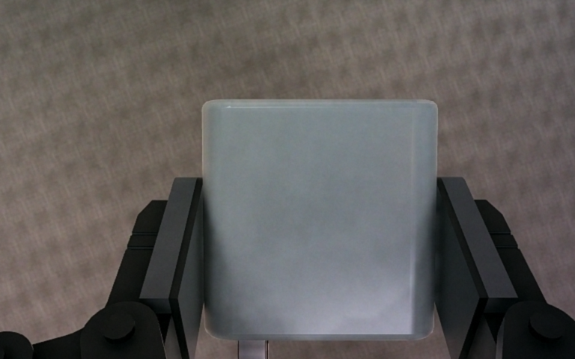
pixel (350,220) observed depth - 108 millimeters
pixel (442,348) to the white power adapter seen at (323,182) depth separation - 80 millimeters
pixel (287,156) distance from viewpoint - 107 millimeters
depth at pixel (504,339) - 81 millimeters
the white power adapter seen at (323,182) ↔ pixel (15,27) distance - 133 millimeters
pixel (153,254)–pixel (510,90) distance - 141 millimeters
pixel (15,27) distance from viewpoint - 177 millimeters
